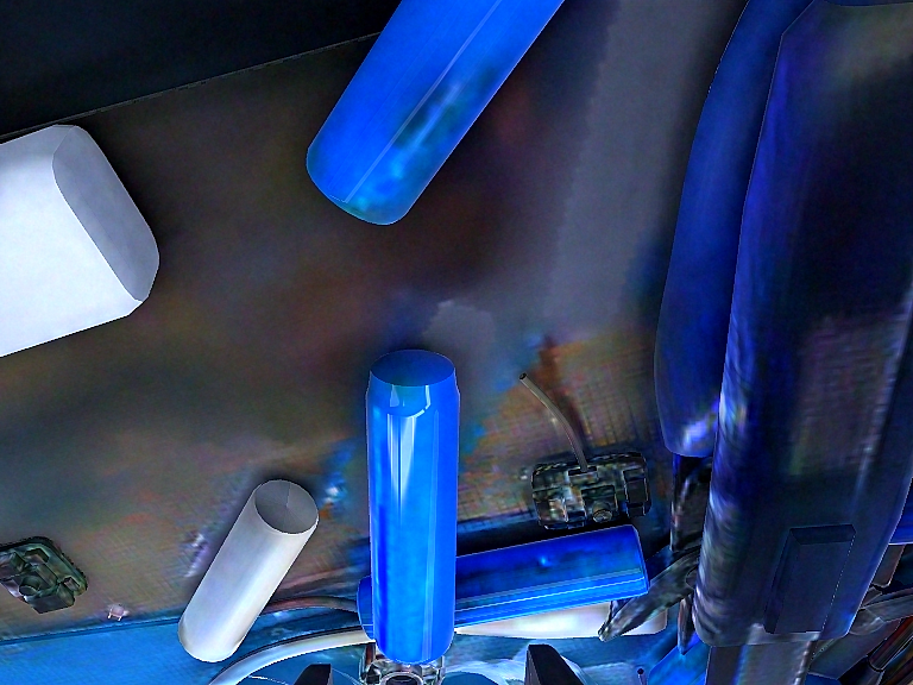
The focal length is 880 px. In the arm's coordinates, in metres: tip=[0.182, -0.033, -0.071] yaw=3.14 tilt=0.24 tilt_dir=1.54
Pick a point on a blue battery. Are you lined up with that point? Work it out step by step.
Blue battery: at (421, 473)
Going straight down, the gripper lands at: (429, 534)
Gap right in the picture ~ -0.001 m
Gap up in the picture ~ 0.011 m
Picture right, in the arm's axes = (cos(yaw), sin(yaw)) = (cos(3.14), sin(3.14)) = (-1.000, 0.002)
Picture up, in the arm's axes = (-sin(yaw), cos(yaw)) = (-0.002, -1.000)
Move = gap right * picture right + gap up * picture up = -0.001 * (-1.000, 0.002) + 0.011 * (-0.002, -1.000) = (0.001, -0.011) m
Goal = tip + move = (0.182, -0.033) + (0.001, -0.011) = (0.183, -0.044) m
Length of the move = sqrt(0.001**2 + (-0.011)**2) = 0.011 m
Lined up (within 0.02 m)? 0.011 < 0.02, so yes
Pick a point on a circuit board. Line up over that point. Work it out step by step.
Circuit board: at (581, 503)
Going straight down, the gripper lands at: (429, 534)
Gap right in the picture ~ 0.028 m
Gap up in the picture ~ -0.012 m (as if seen from straight overhead; perspective puts the point's pixel above the landing spot)
Picture right, in the arm's axes = (cos(yaw), sin(yaw)) = (cos(3.14), sin(3.14)) = (-1.000, 0.002)
Picture up, in the arm's axes = (-sin(yaw), cos(yaw)) = (-0.002, -1.000)
Move = gap right * picture right + gap up * picture up = 0.028 * (-1.000, 0.002) + (-0.012) * (-0.002, -1.000) = (-0.028, 0.012) m
Goal = tip + move = (0.182, -0.033) + (-0.028, 0.012) = (0.154, -0.021) m
Length of the move = sqrt((-0.028)**2 + 0.012**2) = 0.030 m
Lined up to begin with (within 0.02 m)? 0.030 >= 0.02, so no
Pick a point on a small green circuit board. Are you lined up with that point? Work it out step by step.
Small green circuit board: at (48, 572)
Going straight down, the gripper lands at: (429, 534)
Gap right in the picture ~ -0.069 m
Gap up in the picture ~ -0.030 m
Picture right, in the arm's axes = (cos(yaw), sin(yaw)) = (cos(3.14), sin(3.14)) = (-1.000, 0.002)
Picture up, in the arm's axes = (-sin(yaw), cos(yaw)) = (-0.002, -1.000)
Move = gap right * picture right + gap up * picture up = -0.069 * (-1.000, 0.002) + (-0.030) * (-0.002, -1.000) = (0.069, 0.030) m
Goal = tip + move = (0.182, -0.033) + (0.069, 0.030) = (0.251, -0.003) m
Length of the move = sqrt(0.069**2 + 0.030**2) = 0.075 m
Lined up (within 0.02 m)? 0.075 >= 0.02, so no
